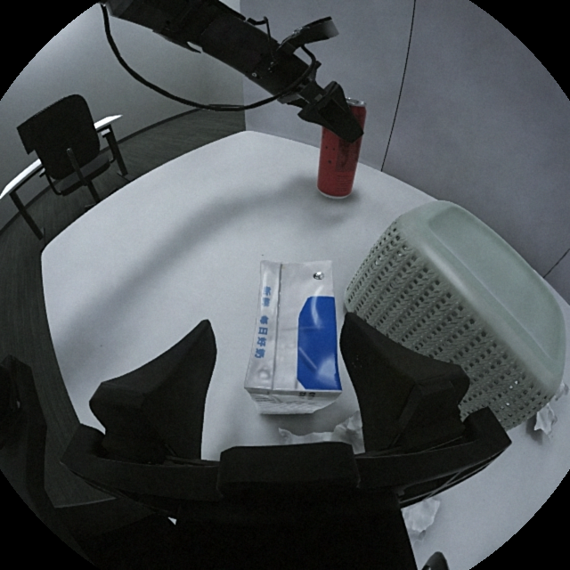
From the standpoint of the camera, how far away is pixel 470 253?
0.125 metres

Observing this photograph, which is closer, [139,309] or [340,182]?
[139,309]

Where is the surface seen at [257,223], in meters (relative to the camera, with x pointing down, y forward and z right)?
(-0.080, 0.294, -0.035)

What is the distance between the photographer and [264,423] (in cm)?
15.9

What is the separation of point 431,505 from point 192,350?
208 millimetres

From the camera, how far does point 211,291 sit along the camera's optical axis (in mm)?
231

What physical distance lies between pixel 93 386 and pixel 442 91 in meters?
0.598

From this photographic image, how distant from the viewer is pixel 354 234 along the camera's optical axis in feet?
0.929

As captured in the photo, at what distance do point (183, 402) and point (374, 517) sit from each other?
6.9cm

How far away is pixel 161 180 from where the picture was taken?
15.12 inches

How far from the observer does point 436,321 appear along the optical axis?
0.396 ft

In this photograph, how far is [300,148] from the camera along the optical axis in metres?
0.454

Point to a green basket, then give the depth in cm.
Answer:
[471, 281], 10.6 cm

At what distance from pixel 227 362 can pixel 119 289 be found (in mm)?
166

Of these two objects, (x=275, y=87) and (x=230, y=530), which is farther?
(x=275, y=87)

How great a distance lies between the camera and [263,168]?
38.9 centimetres

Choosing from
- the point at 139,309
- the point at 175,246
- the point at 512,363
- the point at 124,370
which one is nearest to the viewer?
the point at 512,363

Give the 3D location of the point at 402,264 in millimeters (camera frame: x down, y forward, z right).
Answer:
(-13, 136, 75)
